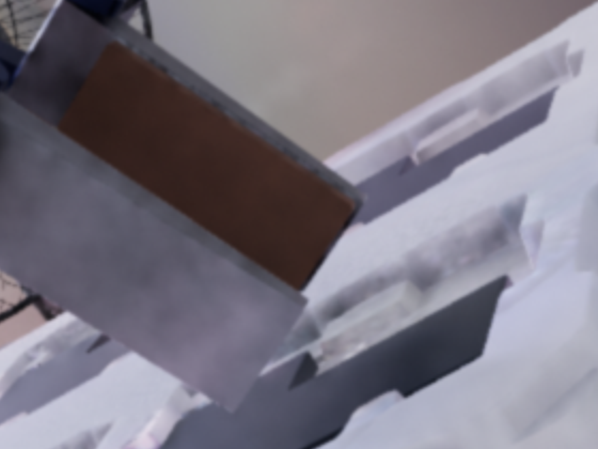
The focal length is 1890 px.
the point at column 212, row 353 depth (from camera):
0.296 m
depth at the point at column 193, row 274:
0.292 m
front-most of the point at column 103, row 261, the point at column 210, row 101:
the point at column 103, row 261
the point at column 295, row 202 camera range:
0.342 m
the point at column 88, row 315 depth from viewpoint:
0.296 m
